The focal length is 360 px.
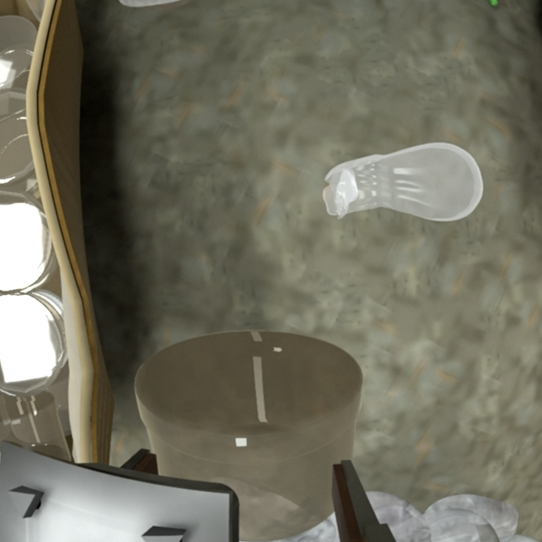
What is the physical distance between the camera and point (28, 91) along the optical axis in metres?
0.144

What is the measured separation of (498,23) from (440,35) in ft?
0.316

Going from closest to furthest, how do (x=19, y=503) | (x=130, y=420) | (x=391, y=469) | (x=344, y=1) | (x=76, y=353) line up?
(x=19, y=503) < (x=76, y=353) < (x=344, y=1) < (x=391, y=469) < (x=130, y=420)

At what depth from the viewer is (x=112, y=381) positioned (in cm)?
39.5

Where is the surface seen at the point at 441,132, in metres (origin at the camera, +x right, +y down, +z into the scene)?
(0.183, -0.146, 0.334)

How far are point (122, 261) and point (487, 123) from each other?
44.1 cm

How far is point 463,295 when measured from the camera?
34.7 centimetres

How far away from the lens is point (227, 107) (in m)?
0.354

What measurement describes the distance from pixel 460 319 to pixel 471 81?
272 millimetres

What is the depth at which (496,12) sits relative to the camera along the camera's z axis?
12.11 inches

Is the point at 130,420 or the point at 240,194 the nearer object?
the point at 240,194

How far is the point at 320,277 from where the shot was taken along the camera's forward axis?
1.181 ft

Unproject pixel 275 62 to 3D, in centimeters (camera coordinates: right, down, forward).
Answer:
(0.3, -22.6, 34.4)

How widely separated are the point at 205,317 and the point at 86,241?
16.7 centimetres

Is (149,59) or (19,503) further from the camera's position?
(149,59)

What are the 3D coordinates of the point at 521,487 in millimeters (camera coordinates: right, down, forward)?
(342, 322, 359)

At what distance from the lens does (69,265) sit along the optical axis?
0.573ft

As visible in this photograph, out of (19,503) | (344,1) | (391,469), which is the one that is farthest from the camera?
(391,469)

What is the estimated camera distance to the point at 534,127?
0.319 metres

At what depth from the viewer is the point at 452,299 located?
34.9cm

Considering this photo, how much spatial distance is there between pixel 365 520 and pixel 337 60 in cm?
39.5

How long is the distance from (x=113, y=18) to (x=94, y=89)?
0.353ft

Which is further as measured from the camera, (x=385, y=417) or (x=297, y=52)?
(x=385, y=417)
